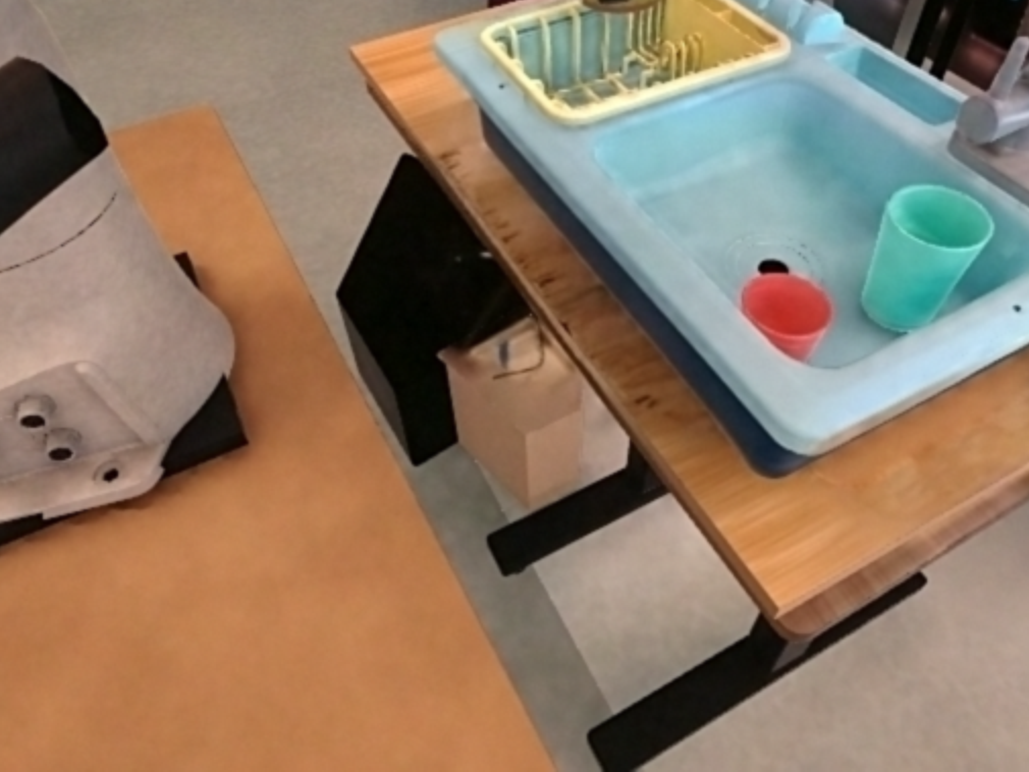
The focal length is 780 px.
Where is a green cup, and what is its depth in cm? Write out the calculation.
Location: (913, 243)
Endpoints: (869, 315), (957, 191)
Apparent span = √((957 - 869)² + (315 - 191)²) = 152 px
Actual span ≈ 7.8 cm
Distance from the camera = focal length · actual span / apparent span = 780 · 7.8 / 152 = 40.0 cm
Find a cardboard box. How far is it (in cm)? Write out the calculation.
Location: (490, 367)
Endpoints: (477, 330), (568, 492)
Apparent span = √((568 - 477)² + (492 - 330)²) = 186 px
Actual span ≈ 27.9 cm
Distance from the camera = focal length · actual span / apparent span = 780 · 27.9 / 186 = 117.0 cm
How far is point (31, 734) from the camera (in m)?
0.356
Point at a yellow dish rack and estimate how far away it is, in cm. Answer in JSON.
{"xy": [714, 35], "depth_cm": 56.4}
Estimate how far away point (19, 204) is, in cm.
7.5
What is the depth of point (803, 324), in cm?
40.5
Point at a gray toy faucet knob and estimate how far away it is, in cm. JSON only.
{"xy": [997, 115], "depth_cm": 39.7}
